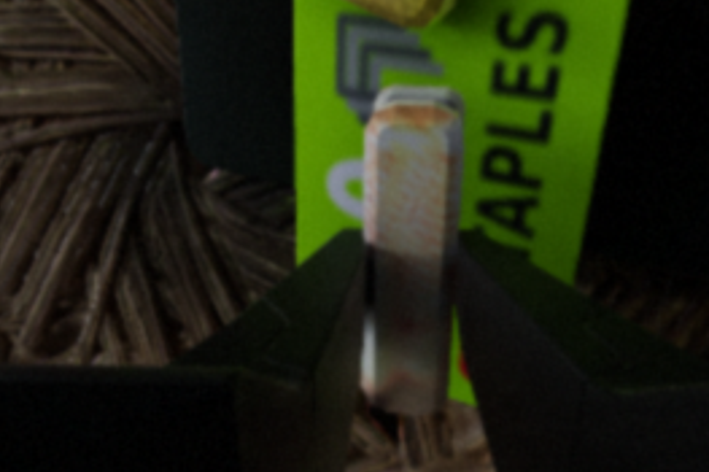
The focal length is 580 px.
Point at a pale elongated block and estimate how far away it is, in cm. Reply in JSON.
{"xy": [408, 163], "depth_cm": 9.1}
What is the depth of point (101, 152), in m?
0.22
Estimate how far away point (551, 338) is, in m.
0.06
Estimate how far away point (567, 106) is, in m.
0.11
